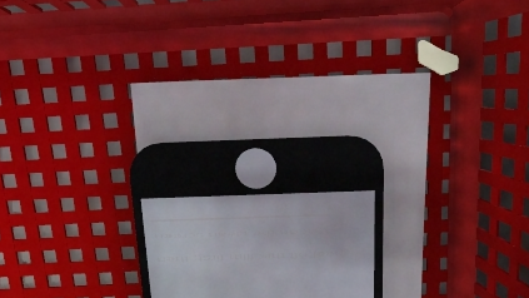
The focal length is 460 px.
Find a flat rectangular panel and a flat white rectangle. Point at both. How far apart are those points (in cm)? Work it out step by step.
Flat rectangular panel: pixel (220, 246), depth ≈ 13.2 cm
Flat white rectangle: pixel (378, 105), depth ≈ 12.5 cm
Gap in the image plane ≈ 5.9 cm
Depth gap = 13.2 − 12.5 = 0.7 cm
Total distance = √(gap in the image plane² + depth gap²) = √(5.9² + 0.7²) = 5.9 cm
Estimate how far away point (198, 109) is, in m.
0.13
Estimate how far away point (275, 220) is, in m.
0.13
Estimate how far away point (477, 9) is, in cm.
11.4
